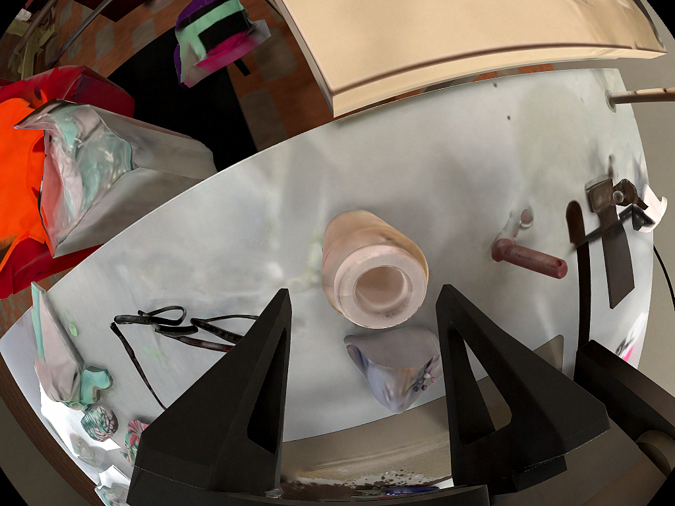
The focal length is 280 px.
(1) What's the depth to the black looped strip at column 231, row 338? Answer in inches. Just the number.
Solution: 6.2
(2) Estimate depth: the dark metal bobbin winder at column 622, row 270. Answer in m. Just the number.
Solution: 0.195
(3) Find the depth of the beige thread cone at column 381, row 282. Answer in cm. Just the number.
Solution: 11.2
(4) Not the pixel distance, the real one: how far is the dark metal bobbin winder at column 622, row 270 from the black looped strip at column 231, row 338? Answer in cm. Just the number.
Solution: 40.0
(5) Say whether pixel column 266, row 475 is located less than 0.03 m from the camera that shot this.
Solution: No
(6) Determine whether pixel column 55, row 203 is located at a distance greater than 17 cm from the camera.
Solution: Yes
